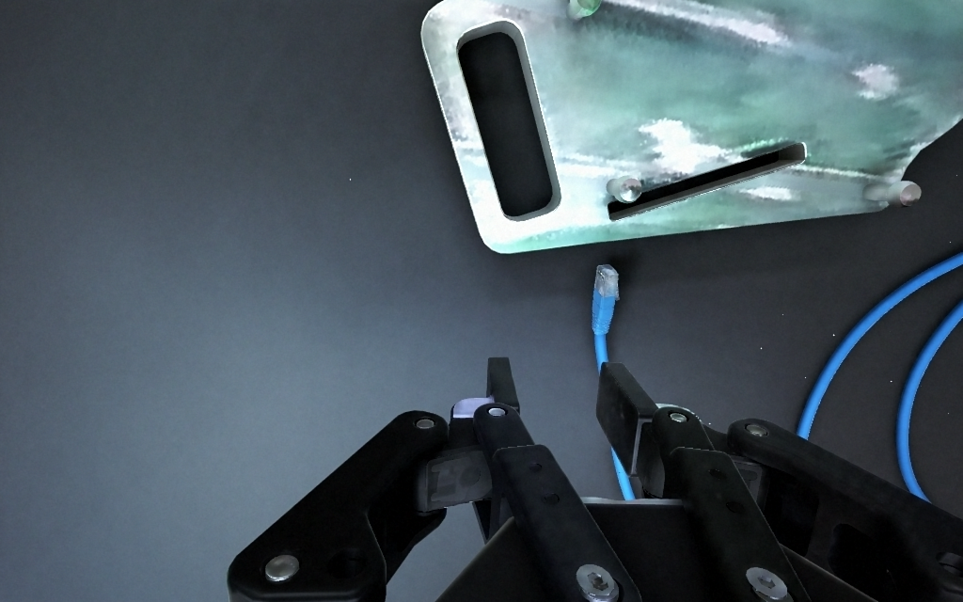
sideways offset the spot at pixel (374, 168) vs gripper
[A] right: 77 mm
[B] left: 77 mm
B

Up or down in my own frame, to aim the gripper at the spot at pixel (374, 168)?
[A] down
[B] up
B

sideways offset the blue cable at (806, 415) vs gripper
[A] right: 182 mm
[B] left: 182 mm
A

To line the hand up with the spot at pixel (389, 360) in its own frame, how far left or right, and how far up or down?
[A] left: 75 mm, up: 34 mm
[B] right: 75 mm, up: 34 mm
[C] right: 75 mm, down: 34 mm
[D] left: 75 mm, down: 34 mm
D

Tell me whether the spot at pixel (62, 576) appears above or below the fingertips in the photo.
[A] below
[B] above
A

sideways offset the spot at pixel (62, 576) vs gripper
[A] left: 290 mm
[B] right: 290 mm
A

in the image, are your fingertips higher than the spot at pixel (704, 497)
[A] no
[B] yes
B

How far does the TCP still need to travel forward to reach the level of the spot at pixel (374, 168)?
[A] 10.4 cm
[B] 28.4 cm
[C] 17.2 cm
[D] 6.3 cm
A

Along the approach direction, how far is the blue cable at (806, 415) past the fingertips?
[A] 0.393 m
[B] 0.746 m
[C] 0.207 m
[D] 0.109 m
D

